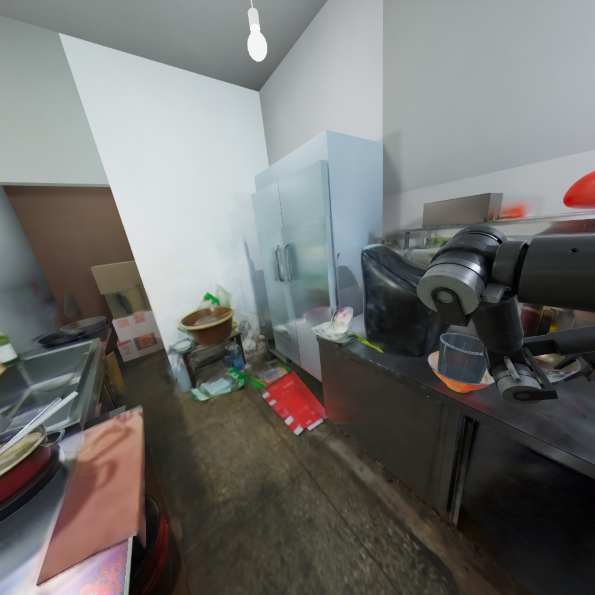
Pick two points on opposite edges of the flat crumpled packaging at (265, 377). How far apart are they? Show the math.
Real span ~ 45.3 cm
Edges: (253, 386), (286, 363)
Span in pixels = sqrt((286 - 253)**2 + (386 - 363)**2) = 40 px
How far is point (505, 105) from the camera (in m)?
1.006
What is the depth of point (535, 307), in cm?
99.4
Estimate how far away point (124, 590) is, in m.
0.448
